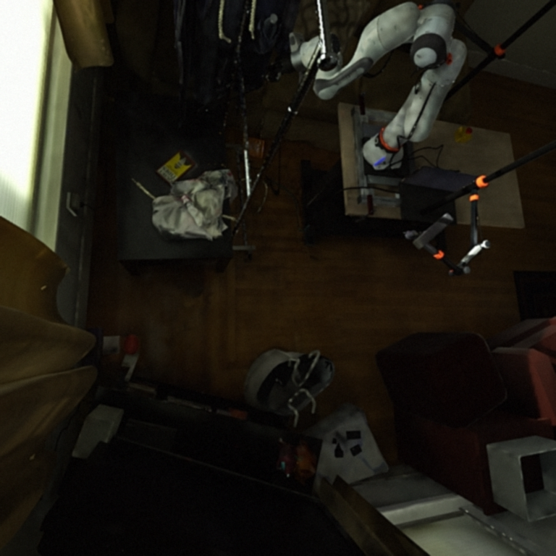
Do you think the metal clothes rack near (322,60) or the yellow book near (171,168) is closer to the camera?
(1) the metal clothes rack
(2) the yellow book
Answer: (1)
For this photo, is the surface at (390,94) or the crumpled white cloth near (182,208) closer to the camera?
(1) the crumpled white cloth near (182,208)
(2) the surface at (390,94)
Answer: (1)
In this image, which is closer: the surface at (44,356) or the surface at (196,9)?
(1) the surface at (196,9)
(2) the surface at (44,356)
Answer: (2)
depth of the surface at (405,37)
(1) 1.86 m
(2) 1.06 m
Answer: (2)
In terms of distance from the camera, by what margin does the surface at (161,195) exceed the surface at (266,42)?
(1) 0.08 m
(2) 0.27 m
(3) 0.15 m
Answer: (2)
